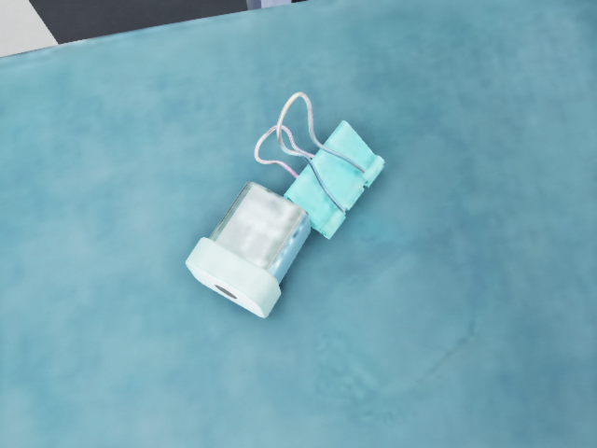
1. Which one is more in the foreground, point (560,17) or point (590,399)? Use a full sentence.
The nearer to the camera, of point (560,17) and point (590,399), is point (590,399).
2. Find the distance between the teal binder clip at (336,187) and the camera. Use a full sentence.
The camera's distance to the teal binder clip at (336,187) comes out to 21.9 centimeters.
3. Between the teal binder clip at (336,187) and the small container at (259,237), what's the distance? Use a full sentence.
distance from the teal binder clip at (336,187) to the small container at (259,237) is roughly 3.3 centimeters
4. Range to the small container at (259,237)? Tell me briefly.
The small container at (259,237) sits 20.2 centimeters from the camera.
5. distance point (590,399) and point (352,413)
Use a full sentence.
A straight line from point (590,399) to point (352,413) would be 6.9 centimeters long.
